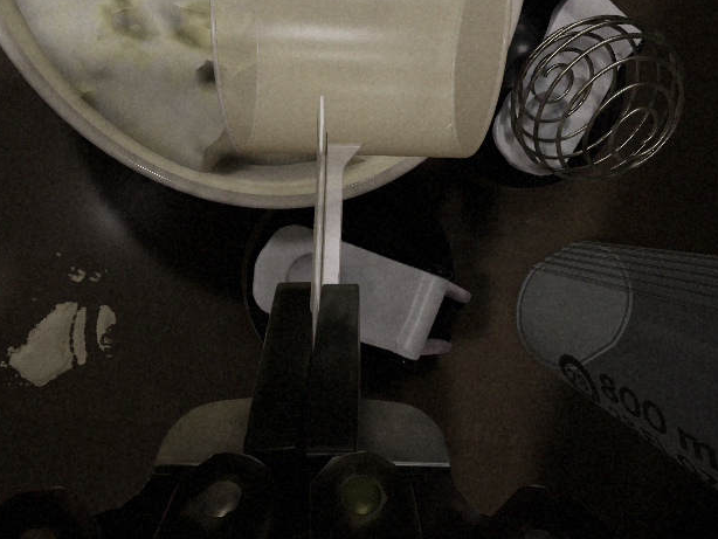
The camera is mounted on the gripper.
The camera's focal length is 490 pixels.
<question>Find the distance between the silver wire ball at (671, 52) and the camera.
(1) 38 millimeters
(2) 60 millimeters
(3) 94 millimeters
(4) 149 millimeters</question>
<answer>(4) 149 millimeters</answer>
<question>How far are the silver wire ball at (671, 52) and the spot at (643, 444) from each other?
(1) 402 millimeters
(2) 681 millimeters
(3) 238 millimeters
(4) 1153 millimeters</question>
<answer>(3) 238 millimeters</answer>
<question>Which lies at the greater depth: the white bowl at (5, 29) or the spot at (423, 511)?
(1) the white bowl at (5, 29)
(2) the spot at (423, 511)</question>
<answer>(1) the white bowl at (5, 29)</answer>
